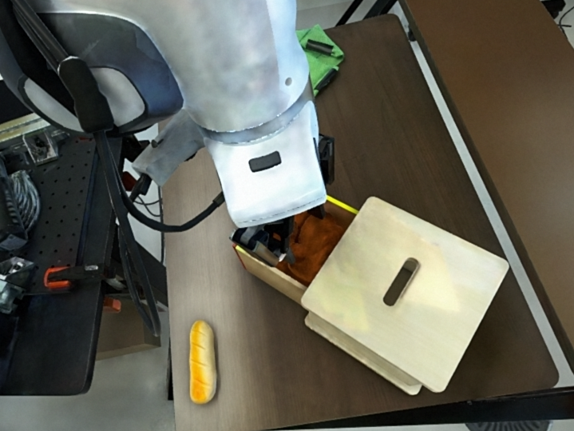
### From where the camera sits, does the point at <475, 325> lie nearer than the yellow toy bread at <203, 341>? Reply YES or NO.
YES

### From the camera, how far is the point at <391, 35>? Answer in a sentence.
The point at <391, 35> lies at roughly 69.9 centimeters from the camera.

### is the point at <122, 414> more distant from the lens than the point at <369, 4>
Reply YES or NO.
NO

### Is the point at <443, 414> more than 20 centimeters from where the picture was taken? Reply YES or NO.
YES

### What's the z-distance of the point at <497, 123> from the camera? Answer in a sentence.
In camera coordinates, the point at <497, 123> has a depth of 44.9 centimeters.

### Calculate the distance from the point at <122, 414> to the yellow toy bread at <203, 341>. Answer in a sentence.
The actual distance between the point at <122, 414> and the yellow toy bread at <203, 341> is close to 88.3 centimeters.

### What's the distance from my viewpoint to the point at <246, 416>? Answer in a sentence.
The depth of the point at <246, 416> is 44.1 centimeters.

